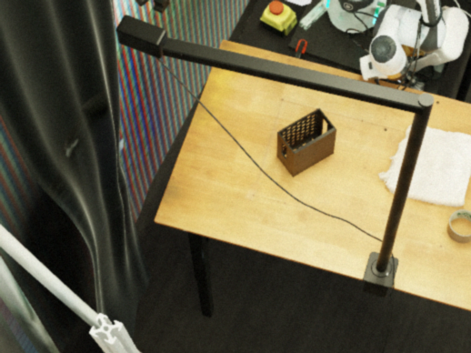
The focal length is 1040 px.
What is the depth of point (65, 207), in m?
2.41
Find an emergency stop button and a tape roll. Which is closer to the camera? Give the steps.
Emergency stop button: at (285, 16), depth ≈ 307.3 cm
Tape roll: at (461, 212), depth ≈ 272.9 cm
Compare the depths: 272.9 < 307.3
Answer: tape roll
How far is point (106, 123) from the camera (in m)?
2.47
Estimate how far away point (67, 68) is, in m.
2.21
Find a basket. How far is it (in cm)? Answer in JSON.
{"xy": [305, 156], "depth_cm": 273.7}
